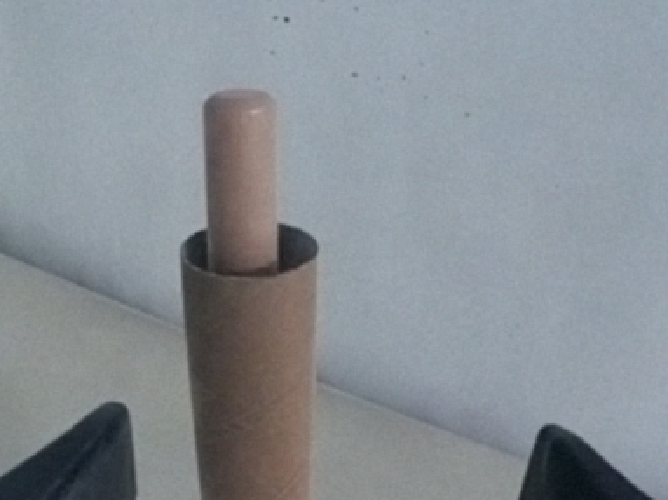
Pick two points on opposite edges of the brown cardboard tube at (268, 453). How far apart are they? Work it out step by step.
Actual span ≈ 4.7 cm
Edge pixels: (195, 453), (311, 453)
Apparent span = 311 - 195 = 116 px
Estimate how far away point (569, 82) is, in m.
0.422
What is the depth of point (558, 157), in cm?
44.6
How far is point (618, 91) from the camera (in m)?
0.407
